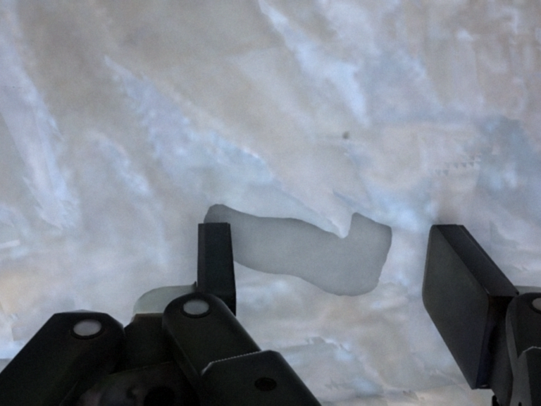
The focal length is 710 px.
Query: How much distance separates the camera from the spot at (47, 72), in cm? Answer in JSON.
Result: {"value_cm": 14.0}
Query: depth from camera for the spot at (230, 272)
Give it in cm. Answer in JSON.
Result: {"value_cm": 14.2}
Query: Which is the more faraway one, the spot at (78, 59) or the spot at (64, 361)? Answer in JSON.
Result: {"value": "spot at (78, 59)"}
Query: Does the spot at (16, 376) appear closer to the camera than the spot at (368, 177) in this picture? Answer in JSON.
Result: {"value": true}
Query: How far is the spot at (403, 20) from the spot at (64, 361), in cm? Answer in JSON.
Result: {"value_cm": 9.6}
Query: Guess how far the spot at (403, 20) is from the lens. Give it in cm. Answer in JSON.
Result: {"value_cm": 15.1}
